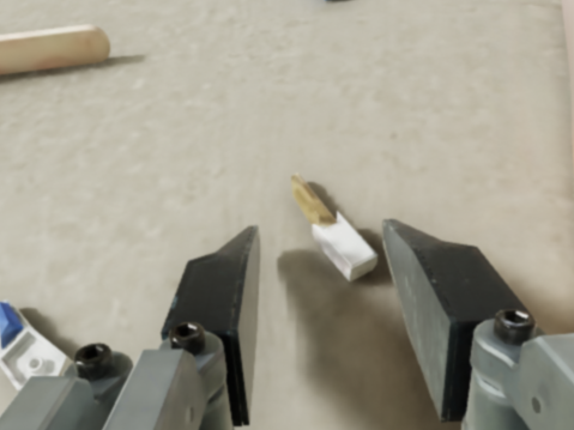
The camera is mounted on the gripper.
Tell me the distance between the camera and the flat stick at (92, 48). Round it.
=> 8 inches
how far away is the spot at (133, 102) from the camera in this shot
Round it.
=> 7 inches
Kindly provide the distance between the spot at (133, 102) and the spot at (302, 17). Round it.
=> 3 inches
Distance of the spot at (337, 65) from the lens? Round it.
=> 8 inches
Determine whether the spot at (309, 113) is positioned at a distance of less than 3.5 inches from the camera.
=> no
Judging by depth only, is the spot at (302, 17) nearer to the viewer than the spot at (427, 176)?
=> no
